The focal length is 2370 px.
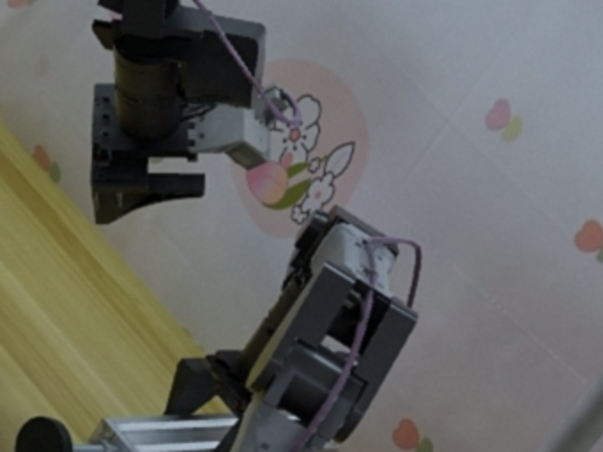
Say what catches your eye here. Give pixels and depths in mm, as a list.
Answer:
- aluminium post (43, 440): 2056 mm

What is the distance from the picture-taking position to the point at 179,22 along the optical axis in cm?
201.7

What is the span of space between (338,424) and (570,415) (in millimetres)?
631

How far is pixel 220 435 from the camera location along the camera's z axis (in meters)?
2.247

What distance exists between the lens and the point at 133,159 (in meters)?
2.108

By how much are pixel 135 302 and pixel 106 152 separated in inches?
19.11

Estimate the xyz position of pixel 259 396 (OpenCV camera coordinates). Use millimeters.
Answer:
(-35, 139, 1934)

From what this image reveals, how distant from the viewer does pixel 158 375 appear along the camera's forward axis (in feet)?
8.110

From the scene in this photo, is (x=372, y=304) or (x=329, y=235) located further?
(x=329, y=235)

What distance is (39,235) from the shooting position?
8.383 ft

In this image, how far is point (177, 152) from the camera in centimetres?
209.4

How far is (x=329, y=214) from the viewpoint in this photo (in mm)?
2169

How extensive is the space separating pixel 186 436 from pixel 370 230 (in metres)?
0.263

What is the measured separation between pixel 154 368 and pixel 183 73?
1.753ft

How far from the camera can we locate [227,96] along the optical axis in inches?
79.65

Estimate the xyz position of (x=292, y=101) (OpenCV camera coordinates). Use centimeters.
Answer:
(-0.8, -11.0, 209.5)
